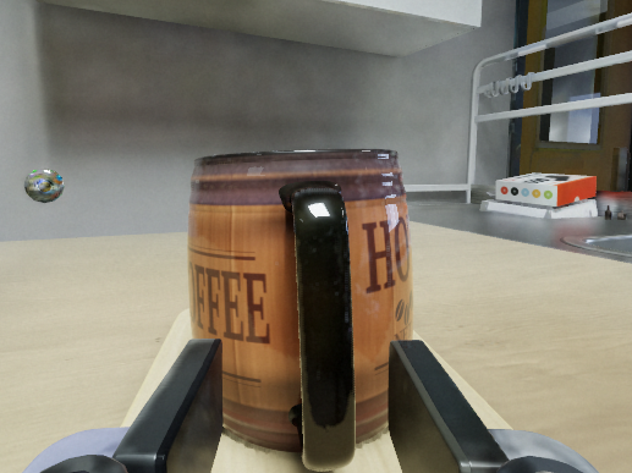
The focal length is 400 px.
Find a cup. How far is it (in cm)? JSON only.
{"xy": [319, 246], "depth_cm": 10.0}
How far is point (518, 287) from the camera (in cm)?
37.2
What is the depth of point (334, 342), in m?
0.101
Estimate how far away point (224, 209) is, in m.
0.134
